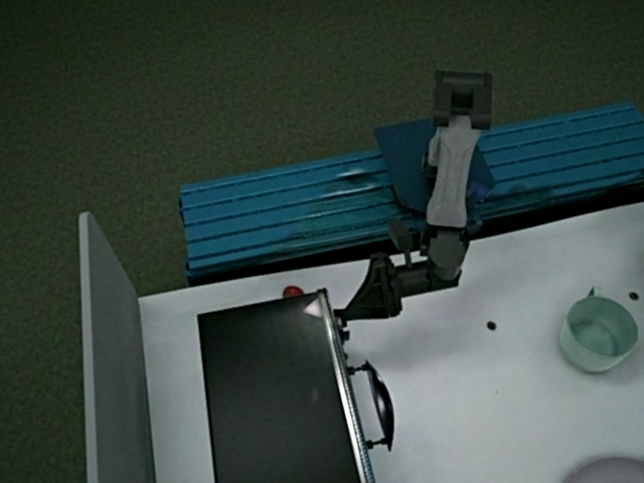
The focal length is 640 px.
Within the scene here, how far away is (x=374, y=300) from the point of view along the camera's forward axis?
1.104 m

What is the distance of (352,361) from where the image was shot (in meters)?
1.231

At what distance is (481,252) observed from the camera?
53.57 inches

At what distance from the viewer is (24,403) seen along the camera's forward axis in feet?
5.958

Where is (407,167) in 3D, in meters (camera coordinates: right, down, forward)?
(0.184, -0.160, 1.392)

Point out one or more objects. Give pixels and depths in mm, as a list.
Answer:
- green cup (598, 339): 1235 mm
- black toaster oven (273, 353): 1022 mm

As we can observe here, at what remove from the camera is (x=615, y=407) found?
1.165 metres

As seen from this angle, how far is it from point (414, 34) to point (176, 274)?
1.414m

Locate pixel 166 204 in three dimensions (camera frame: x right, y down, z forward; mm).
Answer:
(-532, -126, 2197)

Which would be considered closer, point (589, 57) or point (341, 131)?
point (341, 131)

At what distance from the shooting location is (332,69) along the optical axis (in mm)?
2548

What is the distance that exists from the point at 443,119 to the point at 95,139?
1.733m

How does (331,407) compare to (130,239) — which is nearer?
(331,407)

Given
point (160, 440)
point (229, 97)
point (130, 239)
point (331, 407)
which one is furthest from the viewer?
point (229, 97)

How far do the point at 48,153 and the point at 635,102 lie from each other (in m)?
2.176

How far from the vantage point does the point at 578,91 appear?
2.436 metres

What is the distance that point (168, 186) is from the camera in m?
2.241

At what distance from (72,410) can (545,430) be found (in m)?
1.284
